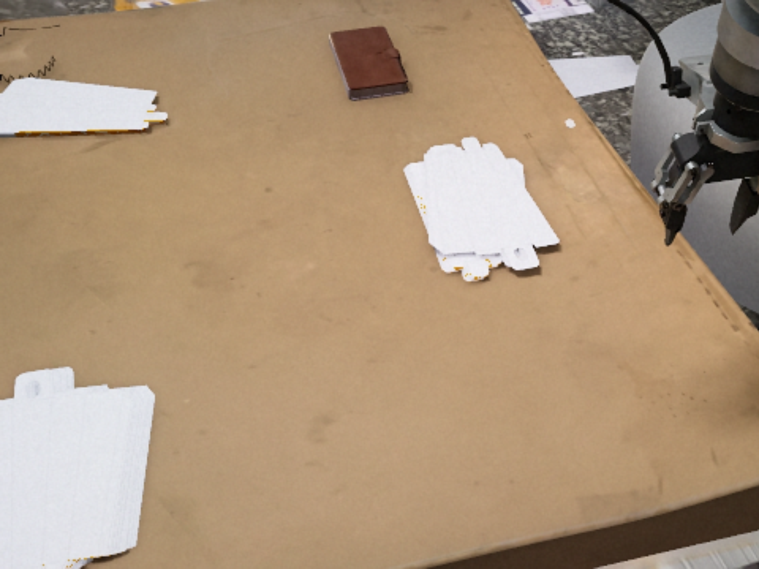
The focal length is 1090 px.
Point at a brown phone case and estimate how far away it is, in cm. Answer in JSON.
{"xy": [369, 75], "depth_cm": 149.9}
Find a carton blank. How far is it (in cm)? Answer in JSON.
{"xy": [494, 198], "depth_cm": 129.6}
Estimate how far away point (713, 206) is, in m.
1.307
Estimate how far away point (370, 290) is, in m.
1.187
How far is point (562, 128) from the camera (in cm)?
142.5
